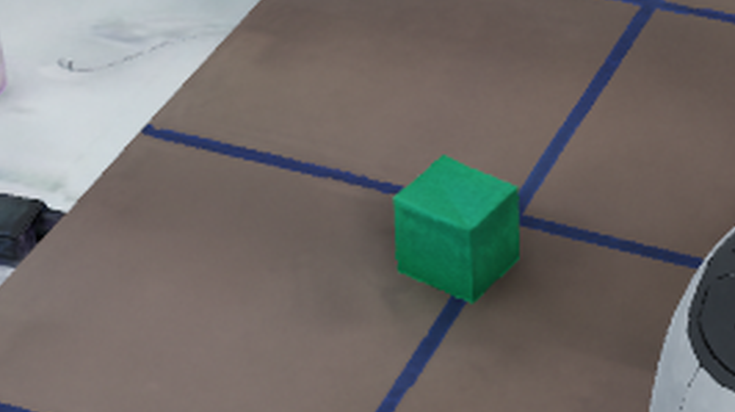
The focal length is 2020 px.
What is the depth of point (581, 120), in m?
1.21
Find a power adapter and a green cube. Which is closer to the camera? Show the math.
Power adapter: pixel (12, 239), depth ≈ 122.4 cm
Green cube: pixel (446, 236), depth ≈ 106.9 cm
Compare the depths: 106.9 < 122.4
Closer: green cube
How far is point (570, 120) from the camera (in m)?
1.21
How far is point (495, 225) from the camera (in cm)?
107.8
